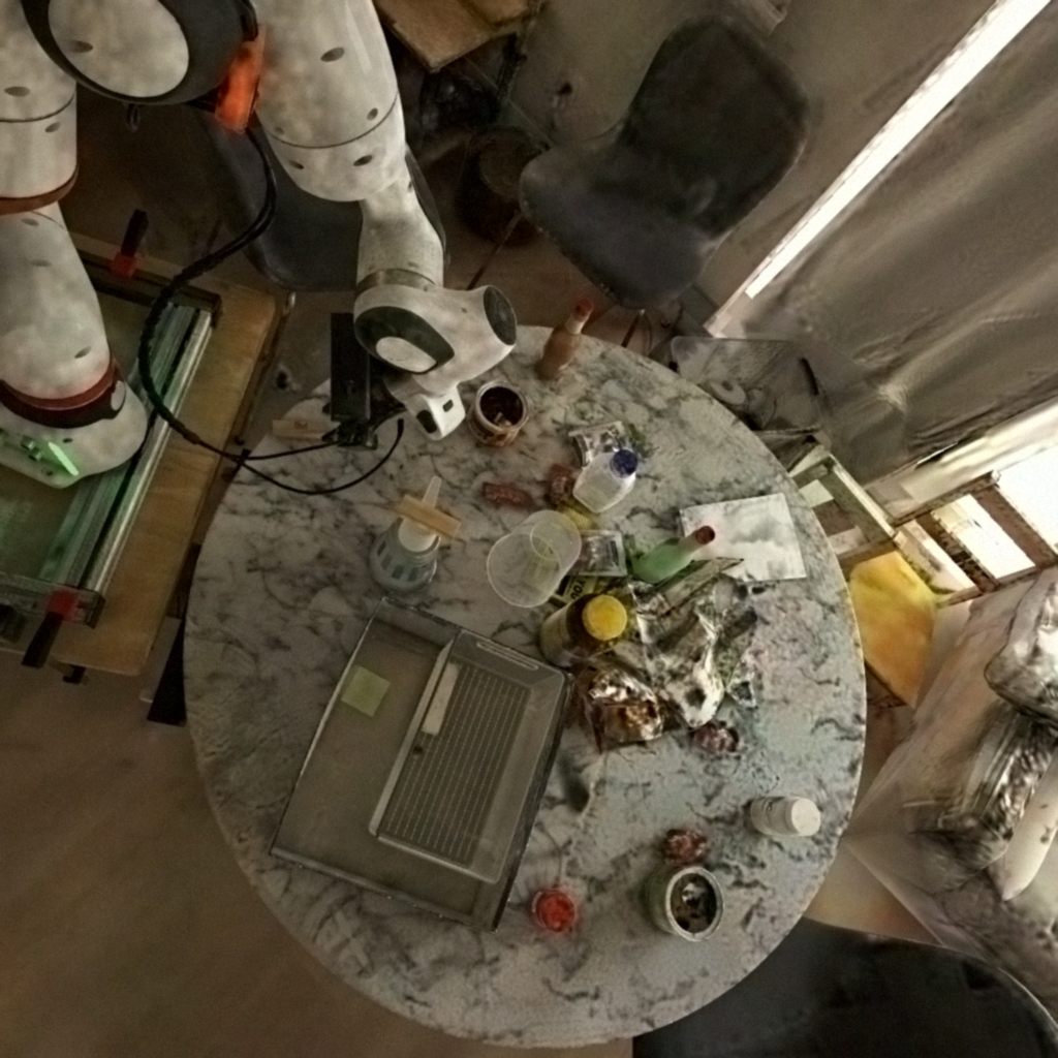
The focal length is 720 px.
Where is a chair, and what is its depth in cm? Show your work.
Location: (735, 89)
Edge pixels: (582, 139), (718, 246)
Span in the image = √((718 − 582)² + (246 − 139)²) = 173 px
True span ≈ 44.1 cm
Distance from the camera = focal length × true span / span in the image = 720 × 44.1 / 173 = 183.5 cm
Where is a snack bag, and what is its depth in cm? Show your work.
Location: (595, 679)
Edge pixels: (600, 658), (625, 741)
Span in the image = √((625 − 600)² + (741 − 658)²) = 87 px
True span ≈ 12.5 cm
Distance from the camera = focal length × true span / span in the image = 720 × 12.5 / 87 = 103.4 cm
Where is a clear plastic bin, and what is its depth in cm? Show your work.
Location: (459, 788)
Edge pixels: (408, 730), (531, 778)
Span in the image = √((531 − 408)² + (778 − 730)²) = 132 px
True span ≈ 16.6 cm
Distance from the camera = focal length × true span / span in the image = 720 × 16.6 / 132 = 90.5 cm
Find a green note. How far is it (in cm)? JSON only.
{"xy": [368, 682], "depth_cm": 95.3}
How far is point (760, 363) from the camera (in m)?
2.13
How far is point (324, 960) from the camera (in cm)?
84.0
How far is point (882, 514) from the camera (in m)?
1.96
